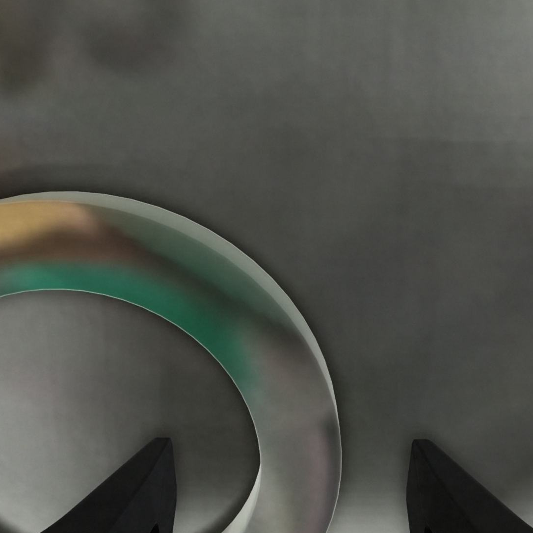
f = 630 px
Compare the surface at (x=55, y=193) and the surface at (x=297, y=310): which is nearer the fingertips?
The surface at (x=297, y=310)

